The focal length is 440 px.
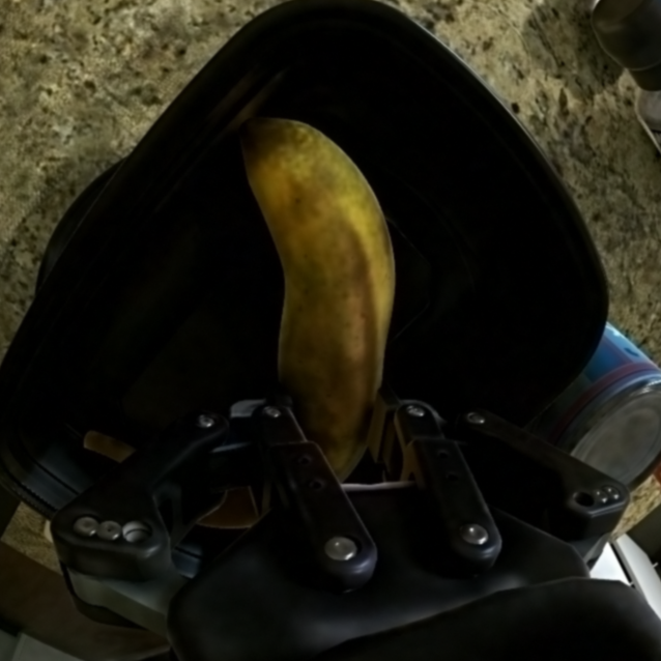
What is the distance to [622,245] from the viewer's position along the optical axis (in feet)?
0.79

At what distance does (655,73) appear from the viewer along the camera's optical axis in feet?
0.51

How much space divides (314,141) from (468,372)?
103 millimetres

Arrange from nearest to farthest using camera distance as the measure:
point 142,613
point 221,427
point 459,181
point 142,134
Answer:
1. point 142,613
2. point 221,427
3. point 459,181
4. point 142,134

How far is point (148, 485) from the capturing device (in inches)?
3.31

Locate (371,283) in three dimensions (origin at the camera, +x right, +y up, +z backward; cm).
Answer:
(1.2, 1.3, -12.6)

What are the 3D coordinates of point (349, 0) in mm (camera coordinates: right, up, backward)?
(8, 73, -80)

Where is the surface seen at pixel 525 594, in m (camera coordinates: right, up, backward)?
(0.022, -0.029, -0.040)

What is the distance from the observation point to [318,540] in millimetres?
72

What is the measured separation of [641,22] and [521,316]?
0.15 metres

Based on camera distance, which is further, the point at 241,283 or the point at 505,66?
the point at 505,66

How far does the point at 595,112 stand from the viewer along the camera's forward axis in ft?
0.65

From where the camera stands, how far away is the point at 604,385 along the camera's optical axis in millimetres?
153

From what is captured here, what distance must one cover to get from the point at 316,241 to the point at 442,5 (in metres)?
0.15

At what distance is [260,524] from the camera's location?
83 millimetres

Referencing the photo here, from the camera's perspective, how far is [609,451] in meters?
0.16

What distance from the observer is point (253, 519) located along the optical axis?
164mm

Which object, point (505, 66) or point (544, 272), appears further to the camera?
point (505, 66)

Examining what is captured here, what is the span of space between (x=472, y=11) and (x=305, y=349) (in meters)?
0.18

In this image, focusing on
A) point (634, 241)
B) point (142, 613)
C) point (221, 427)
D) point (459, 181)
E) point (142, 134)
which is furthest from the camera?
point (634, 241)

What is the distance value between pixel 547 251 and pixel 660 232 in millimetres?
191

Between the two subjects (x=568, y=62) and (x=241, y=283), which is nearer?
(x=241, y=283)

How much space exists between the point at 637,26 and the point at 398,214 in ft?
0.52
